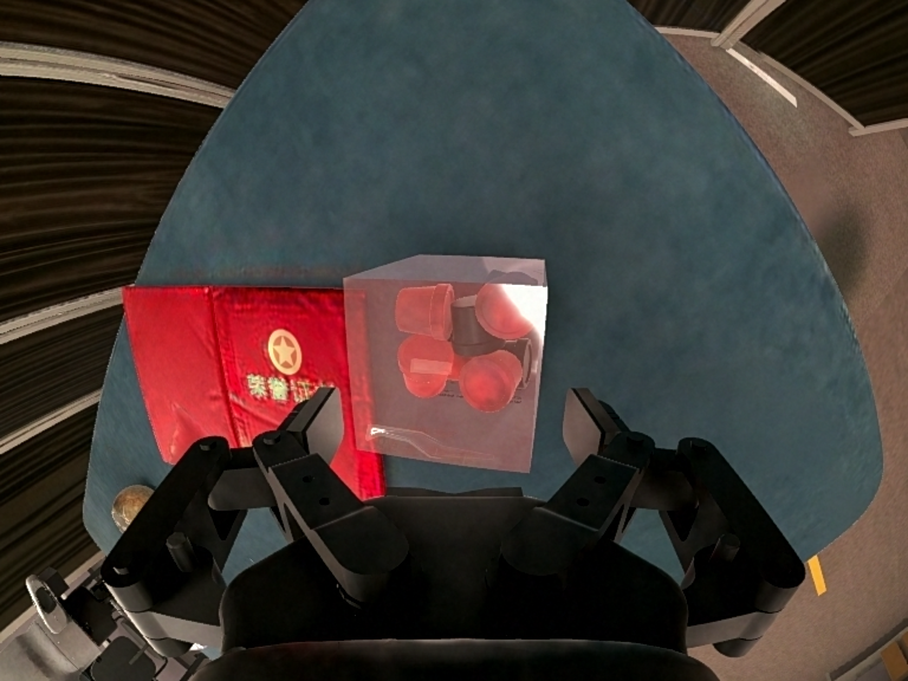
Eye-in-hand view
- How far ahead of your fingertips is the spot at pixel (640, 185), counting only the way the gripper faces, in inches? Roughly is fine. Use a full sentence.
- To be level with the spot at pixel (640, 185), the gripper must still advance 4 in.
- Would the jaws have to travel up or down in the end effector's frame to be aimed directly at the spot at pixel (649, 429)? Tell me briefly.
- Move the gripper down.
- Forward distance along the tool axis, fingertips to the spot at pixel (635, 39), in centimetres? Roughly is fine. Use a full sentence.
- For the fingertips to be even with the spot at pixel (635, 39), the arm must advance 9 cm.
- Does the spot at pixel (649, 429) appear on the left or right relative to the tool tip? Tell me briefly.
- The spot at pixel (649, 429) lies to the gripper's right.
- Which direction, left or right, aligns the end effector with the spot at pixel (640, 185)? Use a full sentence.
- To grasp the spot at pixel (640, 185), the jaws have to slide right.
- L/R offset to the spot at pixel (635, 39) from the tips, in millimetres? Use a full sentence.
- To line the gripper up with the spot at pixel (635, 39), it needs to move 117 mm right.
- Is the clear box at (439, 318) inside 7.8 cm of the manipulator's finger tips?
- Yes
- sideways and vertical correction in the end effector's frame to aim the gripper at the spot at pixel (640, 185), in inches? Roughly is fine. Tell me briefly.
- You'd move 5 in right and 4 in up.
